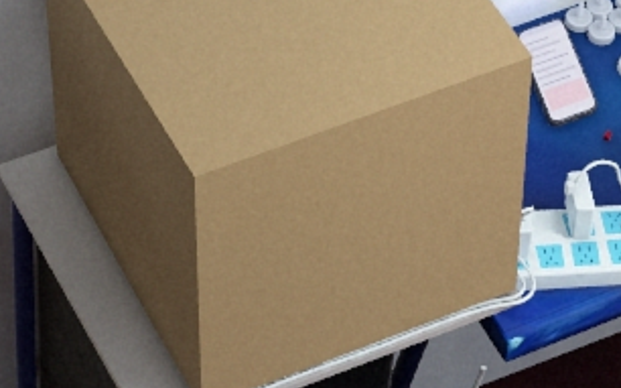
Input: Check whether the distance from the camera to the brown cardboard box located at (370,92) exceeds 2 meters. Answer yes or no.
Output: yes
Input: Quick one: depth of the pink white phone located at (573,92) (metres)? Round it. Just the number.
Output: 4.1
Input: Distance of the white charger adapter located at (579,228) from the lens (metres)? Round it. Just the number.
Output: 3.9
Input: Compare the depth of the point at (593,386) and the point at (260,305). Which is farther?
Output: point at (593,386)
